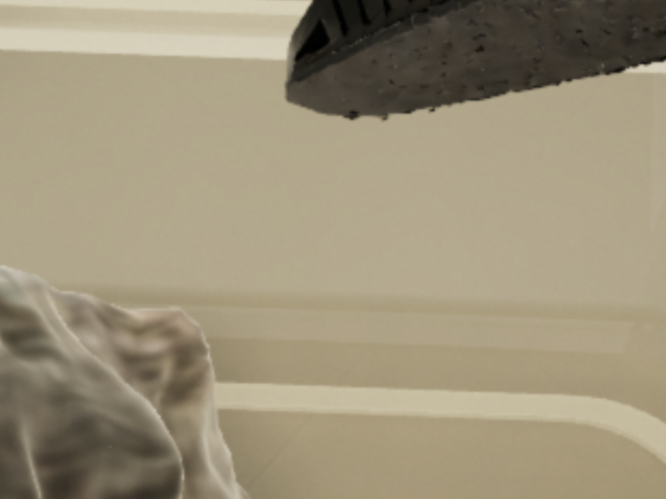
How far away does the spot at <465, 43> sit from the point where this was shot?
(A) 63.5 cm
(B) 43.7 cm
(B) 43.7 cm
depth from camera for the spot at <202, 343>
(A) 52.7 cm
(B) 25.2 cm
(A) 52.7 cm
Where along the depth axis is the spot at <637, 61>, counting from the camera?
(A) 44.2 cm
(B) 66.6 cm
(A) 44.2 cm
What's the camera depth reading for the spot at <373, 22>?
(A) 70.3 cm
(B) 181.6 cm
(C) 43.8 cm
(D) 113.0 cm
(C) 43.8 cm
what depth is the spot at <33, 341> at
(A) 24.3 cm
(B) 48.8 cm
(B) 48.8 cm
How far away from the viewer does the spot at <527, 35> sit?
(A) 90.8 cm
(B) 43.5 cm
(B) 43.5 cm
